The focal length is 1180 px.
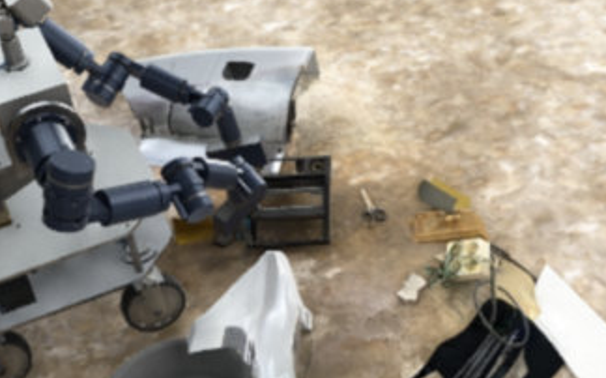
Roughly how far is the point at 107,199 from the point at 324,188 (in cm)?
91.9

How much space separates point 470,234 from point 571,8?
4.160 feet

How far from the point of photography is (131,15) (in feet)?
14.560

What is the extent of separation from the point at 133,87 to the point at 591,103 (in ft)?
4.728

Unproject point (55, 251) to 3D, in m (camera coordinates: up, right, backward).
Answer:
(-0.144, -0.567, -2.747)

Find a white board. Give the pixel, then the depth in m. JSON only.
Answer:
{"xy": [575, 345], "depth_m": 2.836}

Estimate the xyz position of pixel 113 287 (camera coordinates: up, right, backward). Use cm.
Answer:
(-23.3, -45.0, -284.0)

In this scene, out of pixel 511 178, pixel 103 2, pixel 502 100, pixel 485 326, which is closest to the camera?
pixel 485 326

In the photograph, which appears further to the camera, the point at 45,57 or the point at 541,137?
the point at 541,137

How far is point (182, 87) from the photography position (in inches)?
124.13

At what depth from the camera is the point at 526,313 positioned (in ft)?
9.655

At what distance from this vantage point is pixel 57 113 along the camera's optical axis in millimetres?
2619

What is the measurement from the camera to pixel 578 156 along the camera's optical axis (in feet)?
11.248

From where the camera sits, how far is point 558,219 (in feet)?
10.563

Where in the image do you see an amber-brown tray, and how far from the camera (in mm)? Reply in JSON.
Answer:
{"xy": [455, 229], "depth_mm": 3218}

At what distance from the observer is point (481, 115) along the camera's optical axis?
143.85 inches

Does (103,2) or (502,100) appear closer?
(502,100)

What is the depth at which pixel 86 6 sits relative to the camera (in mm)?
4540

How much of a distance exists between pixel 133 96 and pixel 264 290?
109.0 centimetres
